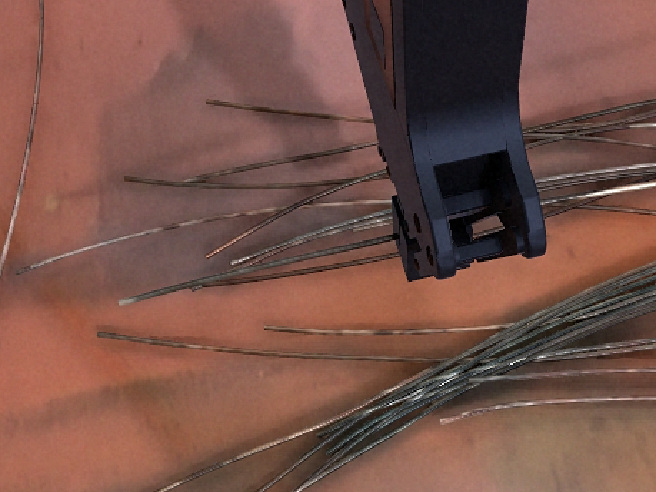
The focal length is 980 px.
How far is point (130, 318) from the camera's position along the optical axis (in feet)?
1.103

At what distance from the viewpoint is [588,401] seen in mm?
309

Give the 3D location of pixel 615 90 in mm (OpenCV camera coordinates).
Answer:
(107, -58, 367)

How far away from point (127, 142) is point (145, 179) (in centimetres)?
2.0

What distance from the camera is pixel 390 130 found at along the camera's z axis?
0.729 feet

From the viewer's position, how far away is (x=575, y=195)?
27.6 centimetres

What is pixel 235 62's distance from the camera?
382mm

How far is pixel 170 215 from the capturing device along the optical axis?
13.91 inches

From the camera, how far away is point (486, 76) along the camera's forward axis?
192 millimetres

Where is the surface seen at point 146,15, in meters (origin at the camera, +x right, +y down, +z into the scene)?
(-0.073, -0.093, 0.394)

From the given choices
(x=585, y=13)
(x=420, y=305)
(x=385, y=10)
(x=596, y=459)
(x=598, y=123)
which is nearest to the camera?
(x=385, y=10)

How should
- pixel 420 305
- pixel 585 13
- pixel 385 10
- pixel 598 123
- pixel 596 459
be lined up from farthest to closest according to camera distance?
pixel 585 13 → pixel 598 123 → pixel 420 305 → pixel 596 459 → pixel 385 10

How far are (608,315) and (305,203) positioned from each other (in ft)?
0.360

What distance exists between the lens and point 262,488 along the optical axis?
30.6 cm

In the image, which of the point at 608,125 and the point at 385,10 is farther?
the point at 608,125

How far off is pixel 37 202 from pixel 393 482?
163 millimetres

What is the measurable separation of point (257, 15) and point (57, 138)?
9.2 cm

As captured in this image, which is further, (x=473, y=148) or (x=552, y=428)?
(x=552, y=428)

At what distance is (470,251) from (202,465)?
0.449ft

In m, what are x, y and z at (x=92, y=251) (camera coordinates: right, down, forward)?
(-0.084, 0.002, 0.348)

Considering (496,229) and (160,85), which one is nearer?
(496,229)

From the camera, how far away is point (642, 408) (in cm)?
31.4

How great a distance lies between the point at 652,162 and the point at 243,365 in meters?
0.163
